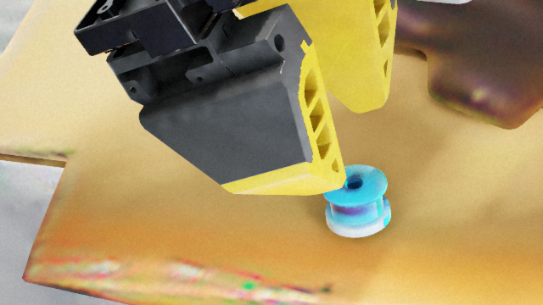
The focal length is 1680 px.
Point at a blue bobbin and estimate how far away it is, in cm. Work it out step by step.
Position in the image: (359, 217)
Edge pixels: (351, 165), (361, 237)
Size in the image = sqrt((361 - 351)^2 + (237 - 165)^2) = 73 px
Actual size ≈ 2.8 cm
Depth = focal length * actual size / size in the image = 1680 * 2.8 / 73 = 64.4 cm
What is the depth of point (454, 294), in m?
0.575
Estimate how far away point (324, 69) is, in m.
0.610
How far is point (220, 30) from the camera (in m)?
0.534
